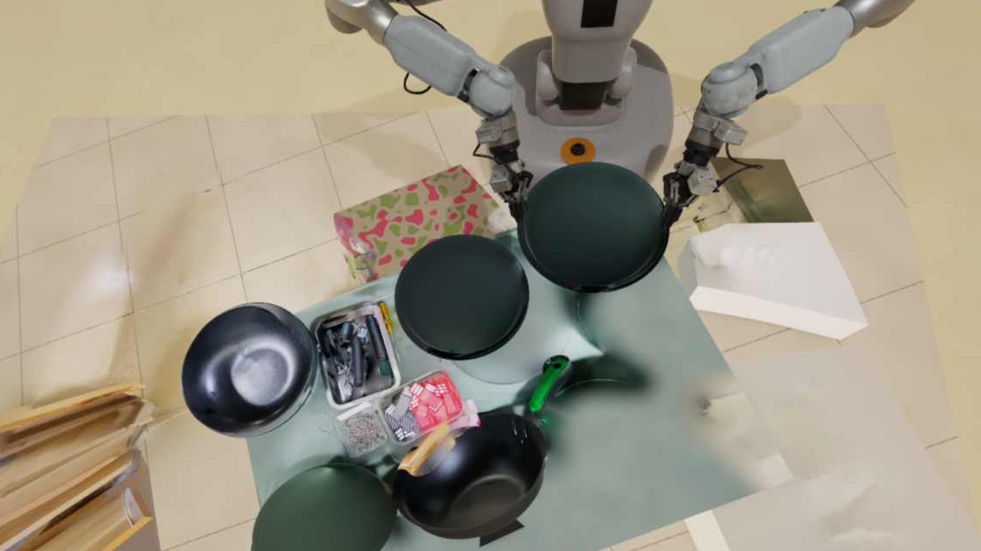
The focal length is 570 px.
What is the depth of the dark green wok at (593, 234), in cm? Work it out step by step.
Physical size ≈ 30.2 cm
Edge pixels: (593, 162), (593, 289)
Apparent size = 289 − 162 = 127 px
Distance from the camera = focal length × physical size / apparent size = 570 × 30.2 / 127 = 135.5 cm
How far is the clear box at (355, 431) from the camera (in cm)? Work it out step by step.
Physical size ≈ 10.1 cm
Edge pixels: (341, 439), (379, 420)
Apparent size = √((379 − 341)² + (439 − 420)²) = 42 px
Distance from the camera = focal length × physical size / apparent size = 570 × 10.1 / 42 = 137.1 cm
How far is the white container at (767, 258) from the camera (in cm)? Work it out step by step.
Physical size ≈ 28.0 cm
Edge pixels: (766, 322), (787, 222)
Apparent size = √((787 − 766)² + (322 − 222)²) = 102 px
Distance from the camera = focal length × physical size / apparent size = 570 × 28.0 / 102 = 156.5 cm
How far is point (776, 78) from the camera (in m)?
1.089
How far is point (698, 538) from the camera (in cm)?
140.2
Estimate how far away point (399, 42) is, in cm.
116.3
